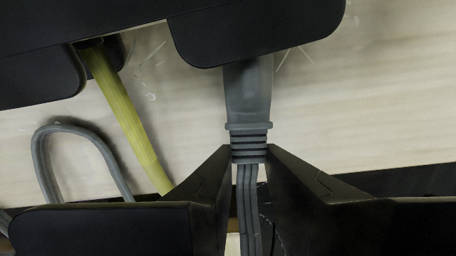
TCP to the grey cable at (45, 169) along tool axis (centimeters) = 2.5
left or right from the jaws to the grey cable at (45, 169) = left
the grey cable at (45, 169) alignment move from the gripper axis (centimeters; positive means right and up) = -12.3, -2.5
